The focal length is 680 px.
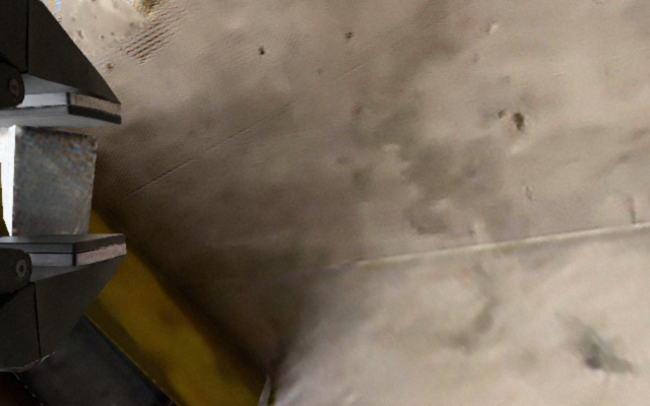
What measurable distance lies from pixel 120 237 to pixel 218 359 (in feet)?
0.37

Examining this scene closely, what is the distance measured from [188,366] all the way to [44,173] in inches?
4.13

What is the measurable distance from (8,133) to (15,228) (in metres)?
0.02

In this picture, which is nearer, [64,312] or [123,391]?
[64,312]

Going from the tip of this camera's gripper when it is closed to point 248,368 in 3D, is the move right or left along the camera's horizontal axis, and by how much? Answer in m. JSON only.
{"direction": "right", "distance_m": 0.031}

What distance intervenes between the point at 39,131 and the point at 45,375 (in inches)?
4.92

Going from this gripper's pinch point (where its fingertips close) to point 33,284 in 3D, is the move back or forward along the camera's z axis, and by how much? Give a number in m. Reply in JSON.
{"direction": "back", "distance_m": 0.043}

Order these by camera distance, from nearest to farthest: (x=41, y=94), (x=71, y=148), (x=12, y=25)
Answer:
(x=12, y=25) → (x=41, y=94) → (x=71, y=148)

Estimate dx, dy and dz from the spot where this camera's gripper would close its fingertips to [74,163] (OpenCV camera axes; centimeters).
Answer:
(0.0, -0.4, 0.1)

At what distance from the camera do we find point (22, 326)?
0.397ft

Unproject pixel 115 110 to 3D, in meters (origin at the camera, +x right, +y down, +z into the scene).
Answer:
(-0.050, -0.022, 0.163)

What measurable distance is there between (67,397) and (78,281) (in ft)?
0.43

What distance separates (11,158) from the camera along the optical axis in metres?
0.16

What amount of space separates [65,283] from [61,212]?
3.8 cm

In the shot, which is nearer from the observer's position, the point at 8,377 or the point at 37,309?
the point at 37,309

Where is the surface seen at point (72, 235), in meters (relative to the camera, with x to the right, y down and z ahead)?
(-0.060, 0.008, 0.161)

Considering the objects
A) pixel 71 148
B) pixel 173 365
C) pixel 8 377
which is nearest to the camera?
pixel 71 148

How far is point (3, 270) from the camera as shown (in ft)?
0.39

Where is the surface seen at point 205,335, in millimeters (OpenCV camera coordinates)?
(-47, 52, 269)

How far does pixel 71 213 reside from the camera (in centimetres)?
17.1

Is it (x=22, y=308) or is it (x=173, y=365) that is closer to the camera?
(x=22, y=308)

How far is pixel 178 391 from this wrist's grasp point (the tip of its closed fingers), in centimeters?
9.3

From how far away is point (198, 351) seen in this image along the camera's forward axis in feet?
0.84

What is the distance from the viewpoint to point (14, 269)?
121 mm

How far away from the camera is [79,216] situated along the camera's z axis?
0.564 ft

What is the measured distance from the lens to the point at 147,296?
255mm

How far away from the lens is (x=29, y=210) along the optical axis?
164 millimetres
